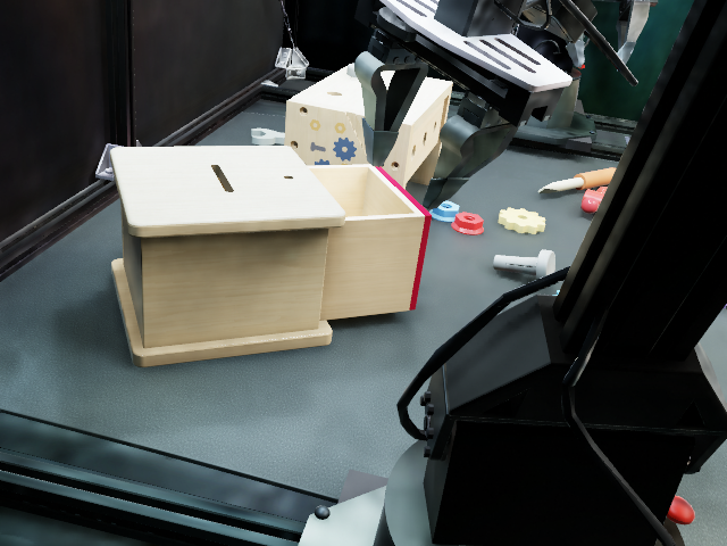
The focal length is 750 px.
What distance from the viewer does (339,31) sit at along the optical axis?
4.326 feet

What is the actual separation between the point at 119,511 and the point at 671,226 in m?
0.319

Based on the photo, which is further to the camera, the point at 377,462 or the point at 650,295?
the point at 377,462

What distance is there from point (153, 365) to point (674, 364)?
39.2 centimetres

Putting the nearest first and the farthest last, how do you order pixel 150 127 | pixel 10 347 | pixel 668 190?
1. pixel 668 190
2. pixel 10 347
3. pixel 150 127

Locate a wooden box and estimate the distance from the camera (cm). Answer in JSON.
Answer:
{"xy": [274, 284], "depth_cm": 55.2}

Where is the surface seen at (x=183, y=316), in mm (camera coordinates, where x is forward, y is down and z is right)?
(537, 31, -129)

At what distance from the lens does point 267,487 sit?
1.470ft

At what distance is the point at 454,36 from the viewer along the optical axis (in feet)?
1.476

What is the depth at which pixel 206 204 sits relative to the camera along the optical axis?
523 millimetres

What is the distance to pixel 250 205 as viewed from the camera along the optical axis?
0.530 m

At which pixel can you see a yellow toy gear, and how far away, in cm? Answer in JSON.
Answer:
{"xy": [527, 222], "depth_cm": 83.8}

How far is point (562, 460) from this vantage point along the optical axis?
10.74 inches

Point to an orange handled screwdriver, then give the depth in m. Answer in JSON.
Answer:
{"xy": [587, 183], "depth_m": 0.970}

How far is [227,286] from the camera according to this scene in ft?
1.766

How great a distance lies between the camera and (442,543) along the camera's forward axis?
29.0 cm

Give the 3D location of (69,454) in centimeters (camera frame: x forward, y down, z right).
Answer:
(45.4, 10.9, -17.7)

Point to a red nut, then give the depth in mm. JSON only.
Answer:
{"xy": [475, 222], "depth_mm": 811}

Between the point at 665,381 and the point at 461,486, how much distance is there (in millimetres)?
84

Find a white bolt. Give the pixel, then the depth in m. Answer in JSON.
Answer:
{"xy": [548, 261], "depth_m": 0.703}

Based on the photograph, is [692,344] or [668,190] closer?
[668,190]

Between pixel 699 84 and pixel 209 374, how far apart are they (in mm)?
433
